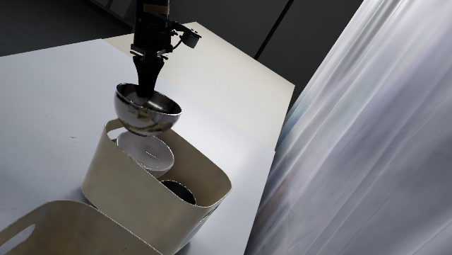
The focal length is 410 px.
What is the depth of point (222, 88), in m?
1.766
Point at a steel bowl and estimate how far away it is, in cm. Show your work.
Location: (145, 114)
Edge pixels: (113, 102), (175, 122)
Apparent size = sqrt((175 - 113)^2 + (122 - 102)^2) = 65 px
Real size: about 10.8 cm
Distance from the camera = focal length * real size / apparent size = 410 * 10.8 / 65 = 68.1 cm
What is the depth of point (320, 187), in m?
0.886
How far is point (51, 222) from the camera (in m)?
0.538
